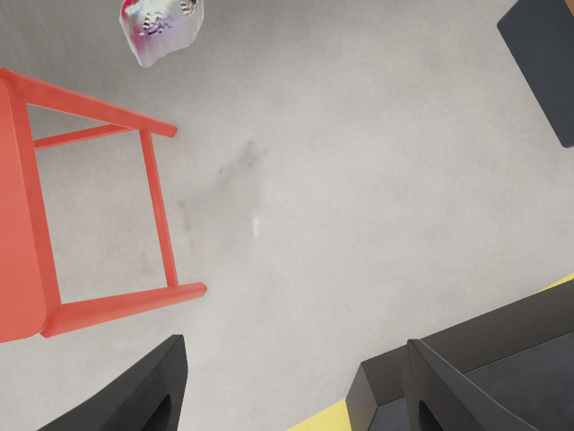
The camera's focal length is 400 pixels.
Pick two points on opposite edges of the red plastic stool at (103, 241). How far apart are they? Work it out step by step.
Actual size: about 34.0 cm
Edge pixels: (103, 100), (103, 323)
Size in pixels = 323 - 100 = 223 px
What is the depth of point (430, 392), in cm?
8.7
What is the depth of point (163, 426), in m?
0.09
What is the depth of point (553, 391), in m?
0.63
